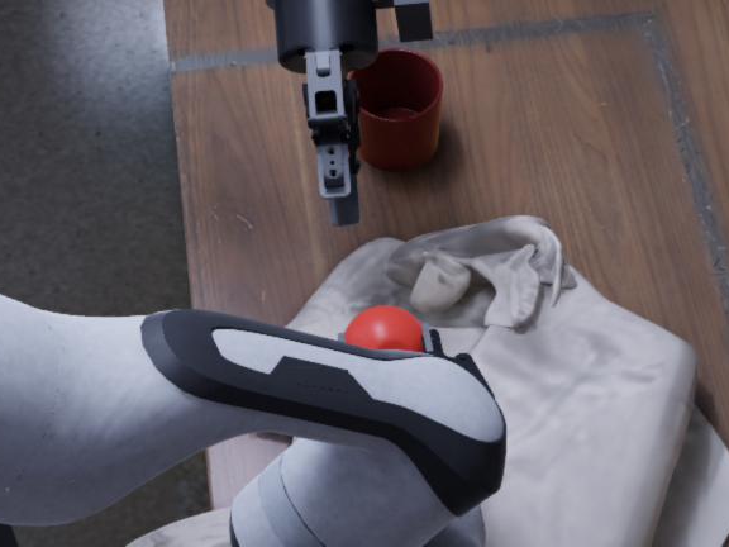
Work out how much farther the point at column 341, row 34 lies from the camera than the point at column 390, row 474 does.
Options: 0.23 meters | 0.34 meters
0.34 meters
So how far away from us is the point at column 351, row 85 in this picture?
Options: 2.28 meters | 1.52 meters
1.52 meters
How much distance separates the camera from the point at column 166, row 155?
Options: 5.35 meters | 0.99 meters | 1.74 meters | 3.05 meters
3.05 meters
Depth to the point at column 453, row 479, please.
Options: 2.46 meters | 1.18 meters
1.18 meters
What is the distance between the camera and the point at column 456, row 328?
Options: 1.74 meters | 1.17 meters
1.74 meters
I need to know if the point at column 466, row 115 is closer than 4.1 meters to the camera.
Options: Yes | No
Yes
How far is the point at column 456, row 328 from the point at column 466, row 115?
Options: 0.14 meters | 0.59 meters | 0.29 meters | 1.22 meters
0.29 meters
